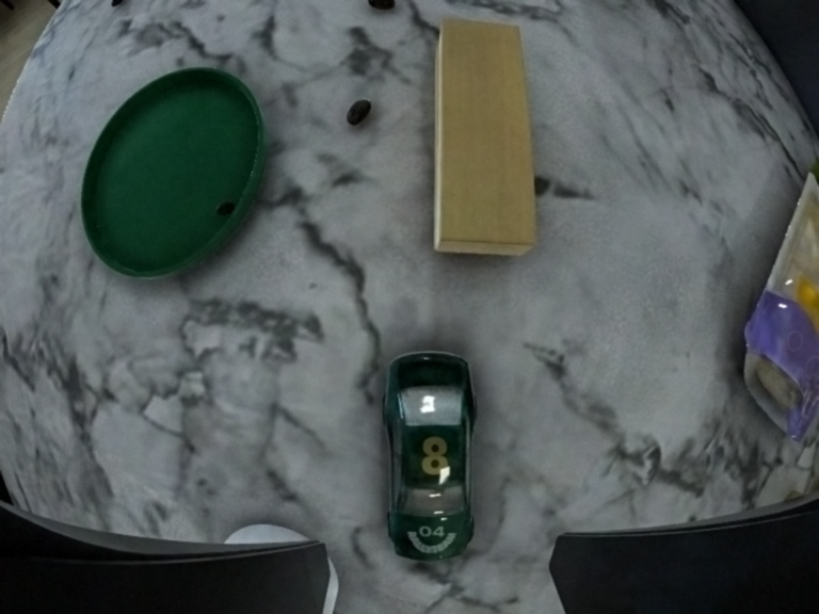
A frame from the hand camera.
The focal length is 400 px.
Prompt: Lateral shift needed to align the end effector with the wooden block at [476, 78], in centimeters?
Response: 1.2 cm right

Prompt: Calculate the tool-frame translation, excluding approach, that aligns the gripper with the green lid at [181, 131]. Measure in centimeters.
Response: 9.6 cm left, then 11.1 cm up

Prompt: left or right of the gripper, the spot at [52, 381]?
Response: left

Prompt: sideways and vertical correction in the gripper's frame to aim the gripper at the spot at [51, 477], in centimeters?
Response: 17.8 cm left, then 3.4 cm down

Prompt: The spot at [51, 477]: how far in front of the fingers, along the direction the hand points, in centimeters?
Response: 4.0 cm

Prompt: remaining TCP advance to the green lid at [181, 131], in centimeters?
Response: 7.5 cm

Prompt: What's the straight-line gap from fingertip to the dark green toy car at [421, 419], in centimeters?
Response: 4.0 cm

